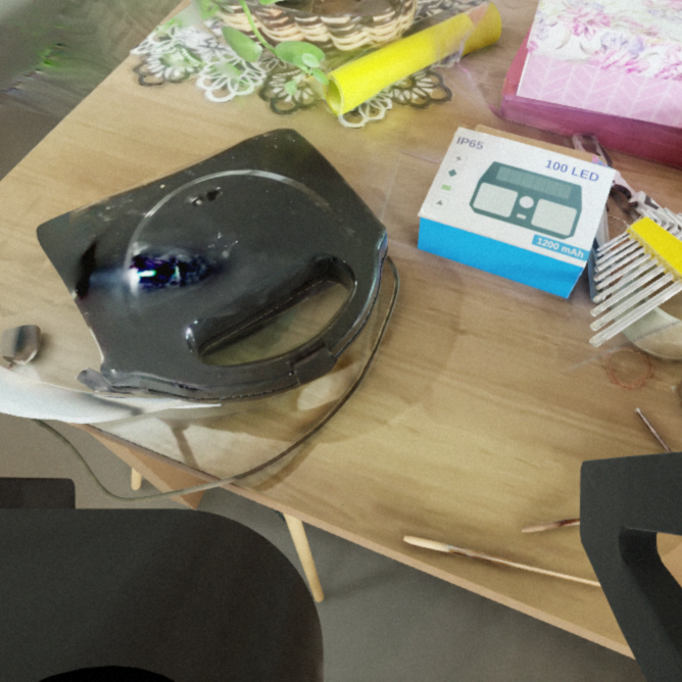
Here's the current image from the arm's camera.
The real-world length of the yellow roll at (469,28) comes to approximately 24 cm.
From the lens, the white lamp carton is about 46 cm away.
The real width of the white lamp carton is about 14 cm.
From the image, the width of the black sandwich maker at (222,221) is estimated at 23 cm.
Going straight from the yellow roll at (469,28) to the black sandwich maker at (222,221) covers 41 cm.
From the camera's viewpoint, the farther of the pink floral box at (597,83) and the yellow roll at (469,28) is the yellow roll.
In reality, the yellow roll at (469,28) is 5 cm wide.
